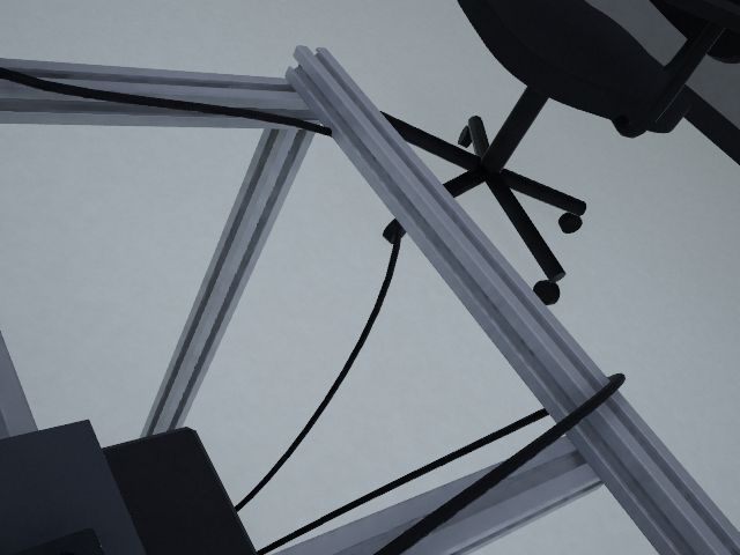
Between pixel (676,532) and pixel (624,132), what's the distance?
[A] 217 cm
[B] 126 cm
B
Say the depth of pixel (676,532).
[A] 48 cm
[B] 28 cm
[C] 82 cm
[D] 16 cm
B
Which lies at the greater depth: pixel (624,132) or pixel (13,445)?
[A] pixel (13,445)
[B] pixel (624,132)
B
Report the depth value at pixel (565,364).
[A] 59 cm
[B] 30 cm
B
